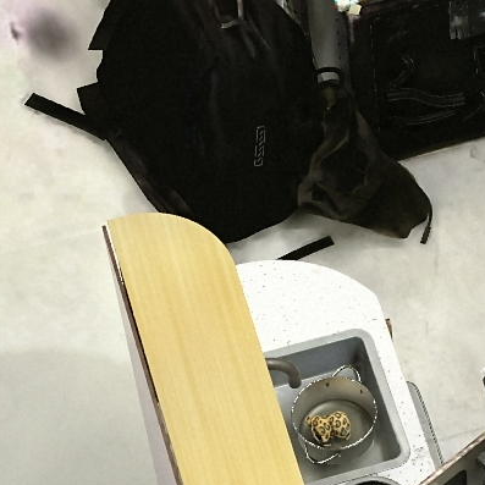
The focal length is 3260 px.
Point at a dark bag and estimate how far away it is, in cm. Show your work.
Position in the image: (384, 202)
Opposite edges: (298, 207), (381, 150)
Size in the image = √((381 - 298)² + (207 - 150)²) = 101 px
Actual size ≈ 17.6 cm
Depth = focal length × actual size / size in the image = 3260 × 17.6 / 101 = 568.1 cm
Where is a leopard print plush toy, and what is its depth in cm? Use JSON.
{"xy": [337, 428], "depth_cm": 490.9}
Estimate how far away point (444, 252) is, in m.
5.716
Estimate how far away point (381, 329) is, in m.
4.960
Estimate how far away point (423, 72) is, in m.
5.720
